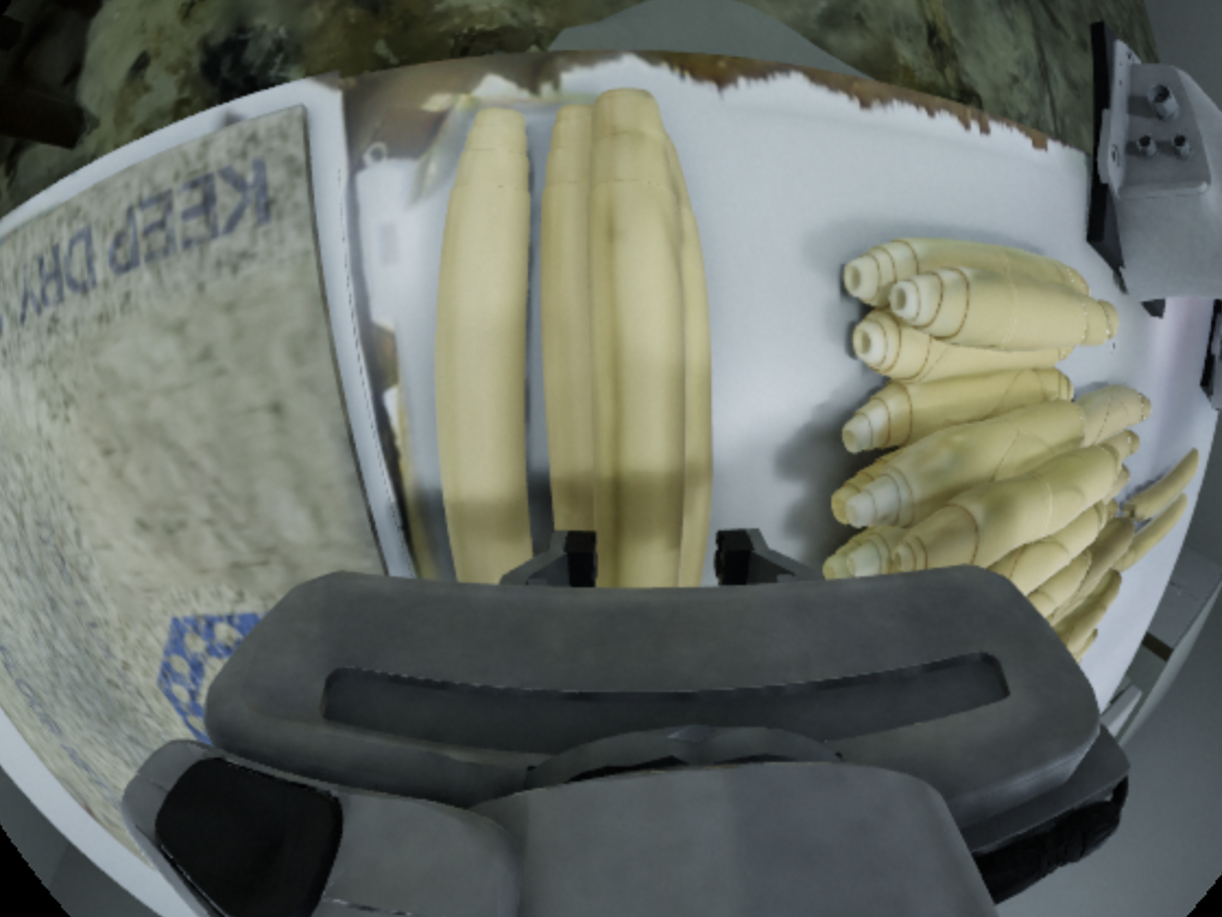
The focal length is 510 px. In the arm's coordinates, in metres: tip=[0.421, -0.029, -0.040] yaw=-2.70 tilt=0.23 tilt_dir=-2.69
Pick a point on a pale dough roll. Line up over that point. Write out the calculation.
Pale dough roll: pixel (998, 298)
Where the gripper would land: (637, 513)
Error right in the picture ≈ 0.142 m
Error up in the picture ≈ 0.093 m
Picture right, in the arm's axes = (cos(yaw), sin(yaw)) = (cos(-2.70), sin(-2.70)) = (-0.904, -0.427)
Picture up, in the arm's axes = (-sin(yaw), cos(yaw)) = (0.427, -0.904)
Move = error right * picture right + error up * picture up = 0.142 * (-0.904, -0.427) + 0.093 * (0.427, -0.904) = (-0.089, -0.145) m
Target = tip + move = (0.421, -0.029) + (-0.089, -0.145) = (0.332, -0.174) m
Length of the move = sqrt((-0.089)^2 + (-0.145)^2) = 0.170 m
Lined up to begin with (within 0.02 m)? 0.170 >= 0.02, so no
